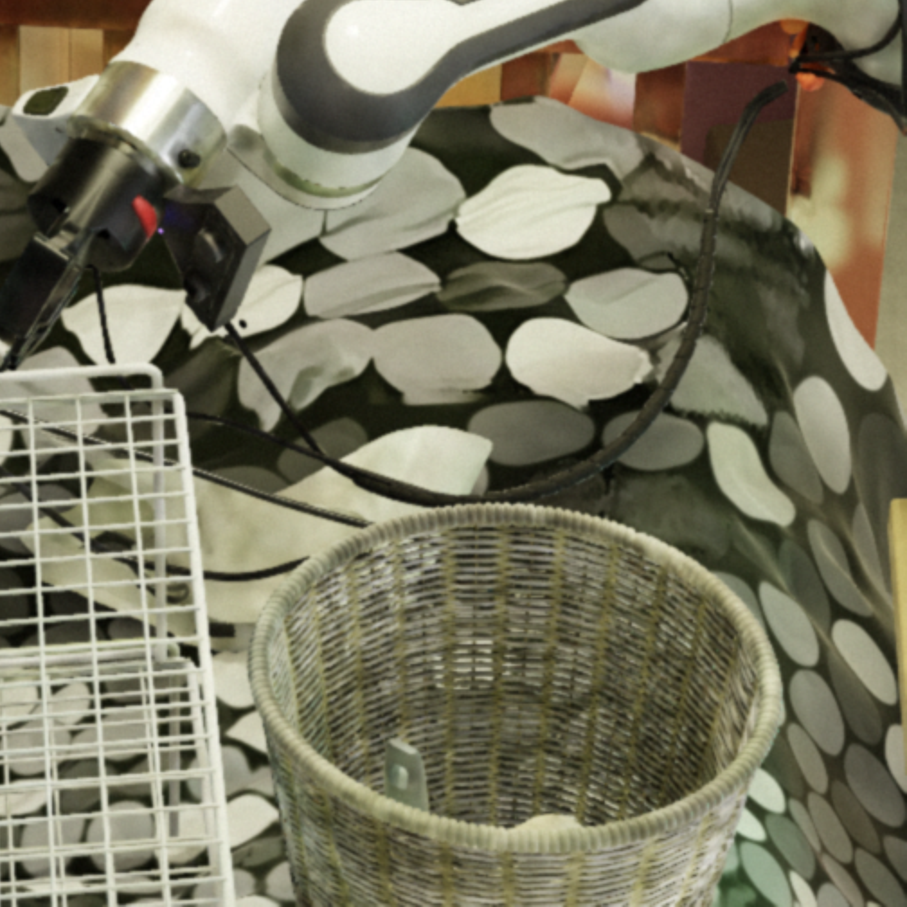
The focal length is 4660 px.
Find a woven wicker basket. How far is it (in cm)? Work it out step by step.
Position in the image: (341, 848)
Opposite edges: (255, 704), (782, 704)
Span in pixels = 782 - 255 = 527 px
Physical span ≈ 27.9 cm
Depth = focal length × physical span / span in pixels = 4660 × 27.9 / 527 = 246.7 cm
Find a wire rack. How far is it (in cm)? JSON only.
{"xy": [211, 711], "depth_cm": 232.6}
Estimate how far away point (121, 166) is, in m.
2.788
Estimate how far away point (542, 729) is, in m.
2.656
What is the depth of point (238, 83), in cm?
283.2
